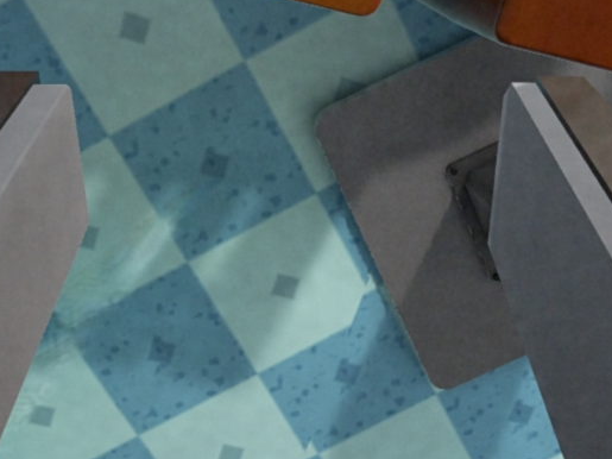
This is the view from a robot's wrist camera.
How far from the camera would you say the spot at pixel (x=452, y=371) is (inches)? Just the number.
52.1
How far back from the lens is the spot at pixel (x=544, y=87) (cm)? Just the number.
7.3
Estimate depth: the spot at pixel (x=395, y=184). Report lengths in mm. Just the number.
1215
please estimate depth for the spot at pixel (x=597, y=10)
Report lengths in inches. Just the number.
5.8
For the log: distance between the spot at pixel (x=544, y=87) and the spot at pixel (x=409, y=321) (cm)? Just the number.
123.1
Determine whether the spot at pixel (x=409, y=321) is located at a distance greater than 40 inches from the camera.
Yes
